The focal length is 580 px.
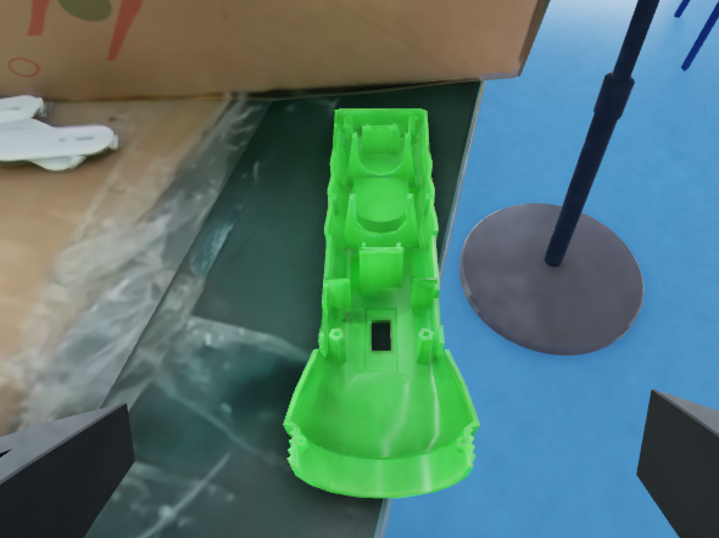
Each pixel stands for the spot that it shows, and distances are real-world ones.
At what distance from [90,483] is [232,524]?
0.102 m

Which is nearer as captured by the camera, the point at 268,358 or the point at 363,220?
the point at 268,358

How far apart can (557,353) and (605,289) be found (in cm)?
15.6

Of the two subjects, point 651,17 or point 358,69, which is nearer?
point 358,69

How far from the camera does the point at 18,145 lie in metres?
0.243

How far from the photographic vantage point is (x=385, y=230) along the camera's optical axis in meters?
0.228

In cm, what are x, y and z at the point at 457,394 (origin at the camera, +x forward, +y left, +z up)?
(17.3, -2.9, -3.7)

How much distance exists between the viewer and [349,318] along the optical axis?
0.664 feet

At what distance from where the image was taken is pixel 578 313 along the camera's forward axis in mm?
1020

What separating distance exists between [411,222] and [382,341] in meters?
0.045

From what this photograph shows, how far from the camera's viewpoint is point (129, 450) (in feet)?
0.302

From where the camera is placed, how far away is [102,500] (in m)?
0.086

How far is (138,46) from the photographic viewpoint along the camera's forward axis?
0.814 ft

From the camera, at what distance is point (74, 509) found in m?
0.080

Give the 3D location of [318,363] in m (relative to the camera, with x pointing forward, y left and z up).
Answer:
(0.180, 0.012, -0.029)

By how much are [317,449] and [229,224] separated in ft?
0.355

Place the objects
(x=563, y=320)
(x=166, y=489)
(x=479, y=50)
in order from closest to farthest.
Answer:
(x=166, y=489)
(x=479, y=50)
(x=563, y=320)

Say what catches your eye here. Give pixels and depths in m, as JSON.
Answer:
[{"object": "green housing", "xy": [373, 269], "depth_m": 0.203}, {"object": "standing fan", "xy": [568, 295], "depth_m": 1.035}]
